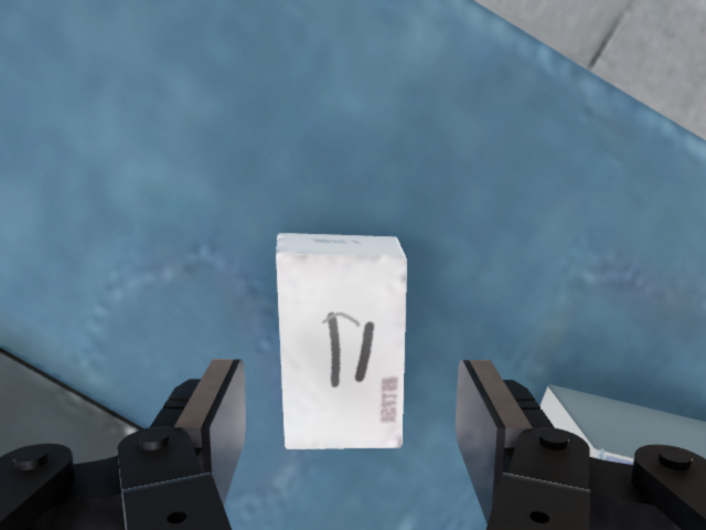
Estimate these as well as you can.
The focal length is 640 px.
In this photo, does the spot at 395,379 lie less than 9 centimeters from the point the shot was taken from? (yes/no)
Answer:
no
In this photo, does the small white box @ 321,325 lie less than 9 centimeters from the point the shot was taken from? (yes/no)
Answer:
no
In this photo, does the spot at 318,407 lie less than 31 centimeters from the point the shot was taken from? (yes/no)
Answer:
yes
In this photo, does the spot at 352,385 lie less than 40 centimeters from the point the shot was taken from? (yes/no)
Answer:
yes
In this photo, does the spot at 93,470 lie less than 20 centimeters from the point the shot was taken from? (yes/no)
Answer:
yes
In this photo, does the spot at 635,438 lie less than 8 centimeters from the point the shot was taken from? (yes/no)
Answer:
no
